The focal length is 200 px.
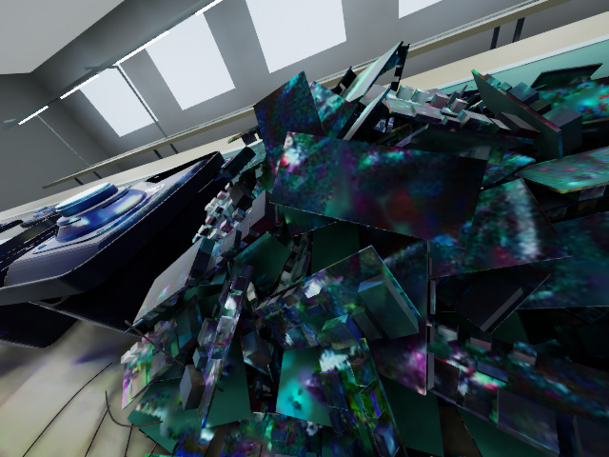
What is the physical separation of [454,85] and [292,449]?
2.771ft

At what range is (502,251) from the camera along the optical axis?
78mm

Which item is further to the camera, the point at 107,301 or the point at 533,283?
the point at 107,301

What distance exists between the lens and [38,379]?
0.21 m

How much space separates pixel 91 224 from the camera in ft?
0.58

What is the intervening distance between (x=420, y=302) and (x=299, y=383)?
7.9 cm

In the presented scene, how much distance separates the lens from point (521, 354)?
0.254 ft

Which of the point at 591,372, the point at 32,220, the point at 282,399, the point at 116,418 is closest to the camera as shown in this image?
the point at 591,372

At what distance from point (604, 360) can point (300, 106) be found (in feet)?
0.56

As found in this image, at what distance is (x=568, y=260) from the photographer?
0.08 metres

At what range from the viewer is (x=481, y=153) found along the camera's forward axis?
75 mm

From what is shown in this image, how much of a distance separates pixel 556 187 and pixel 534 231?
0.03 meters

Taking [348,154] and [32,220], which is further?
[32,220]

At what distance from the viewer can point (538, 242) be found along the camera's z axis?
0.238 feet

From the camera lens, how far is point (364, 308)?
7.9cm

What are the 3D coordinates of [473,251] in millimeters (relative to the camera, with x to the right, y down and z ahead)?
(73, 10, 84)

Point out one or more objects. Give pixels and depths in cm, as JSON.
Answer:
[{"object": "dark speaker housing", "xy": [116, 235], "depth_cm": 16.3}, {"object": "loose circuit board", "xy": [177, 283], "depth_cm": 10.8}]

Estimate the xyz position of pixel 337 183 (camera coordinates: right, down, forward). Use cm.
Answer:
(1.4, -1.9, 8.1)
